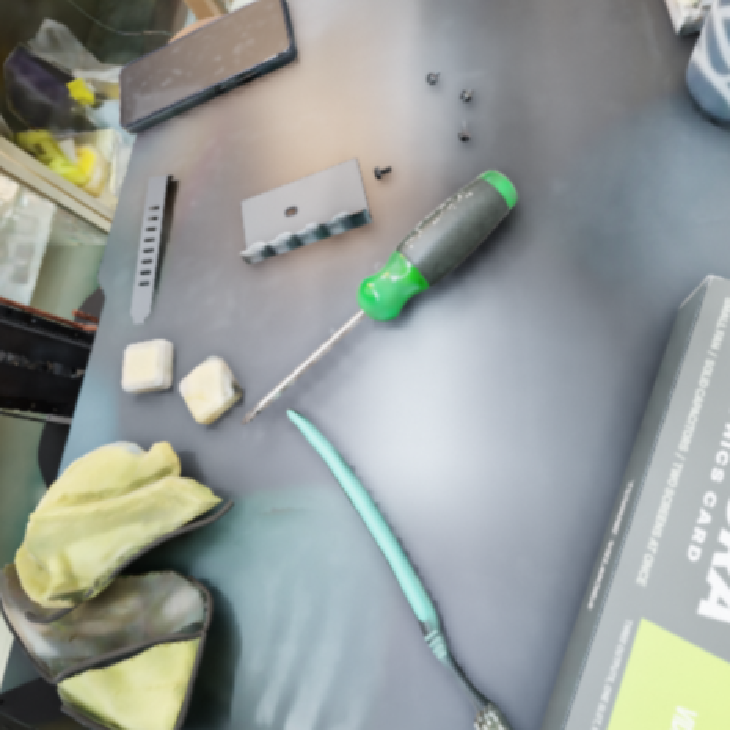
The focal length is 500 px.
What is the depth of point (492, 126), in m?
0.32
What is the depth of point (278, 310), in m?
0.33
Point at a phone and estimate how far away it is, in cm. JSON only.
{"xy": [176, 77], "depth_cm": 42.4}
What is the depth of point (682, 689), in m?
0.17
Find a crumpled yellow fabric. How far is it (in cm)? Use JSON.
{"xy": [79, 620], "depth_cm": 27.1}
